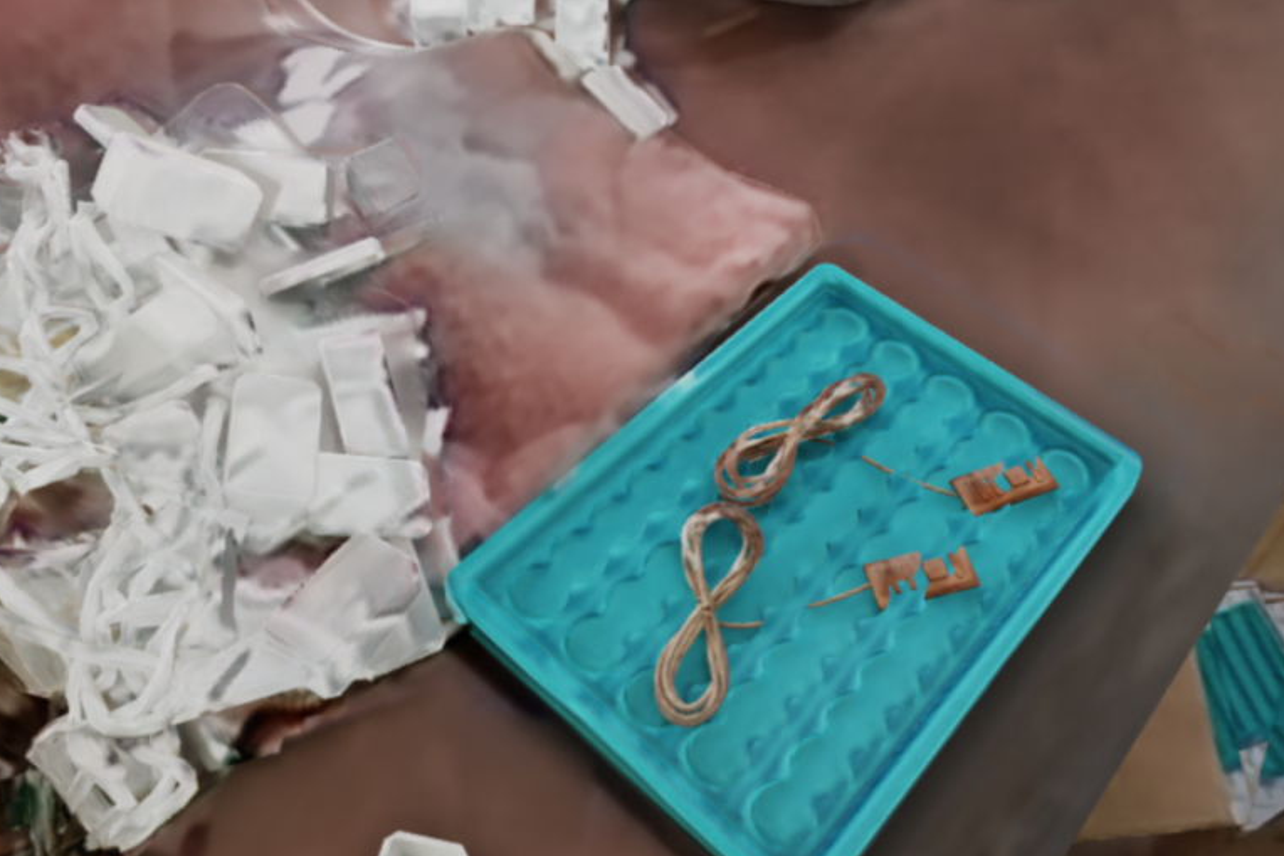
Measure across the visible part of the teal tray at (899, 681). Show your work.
Real span ≈ 9.2 cm
Opposite edges: (618, 432), (978, 699)
Apparent span = √((978 − 618)² + (699 − 432)²) = 448 px
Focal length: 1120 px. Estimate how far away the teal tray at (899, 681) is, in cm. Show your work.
Distance = focal length × real span / apparent span = 1120 × 9.2 / 448 = 23.0 cm
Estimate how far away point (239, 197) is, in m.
0.227
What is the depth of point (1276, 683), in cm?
93.4
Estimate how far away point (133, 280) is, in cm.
22.0
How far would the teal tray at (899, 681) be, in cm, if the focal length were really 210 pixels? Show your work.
Distance = focal length × real span / apparent span = 210 × 9.2 / 448 = 4.3 cm
